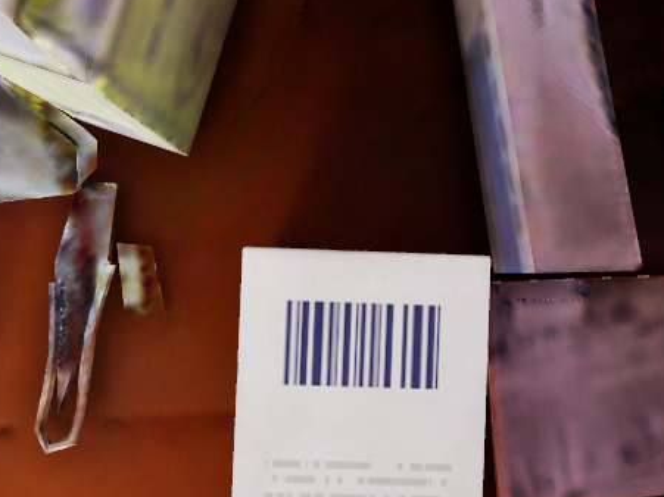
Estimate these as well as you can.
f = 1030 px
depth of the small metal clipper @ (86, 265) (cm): 25.7
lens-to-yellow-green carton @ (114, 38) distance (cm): 16.8
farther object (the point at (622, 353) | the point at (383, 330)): point at (622, 353)
